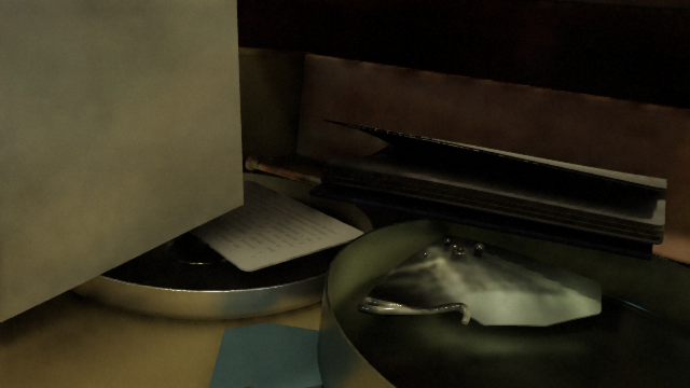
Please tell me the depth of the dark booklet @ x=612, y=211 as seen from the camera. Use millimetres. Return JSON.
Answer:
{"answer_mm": 157}
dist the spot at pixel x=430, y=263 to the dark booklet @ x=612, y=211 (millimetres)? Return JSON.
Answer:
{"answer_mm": 59}
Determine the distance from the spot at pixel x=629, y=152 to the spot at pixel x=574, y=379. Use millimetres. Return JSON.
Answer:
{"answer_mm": 138}
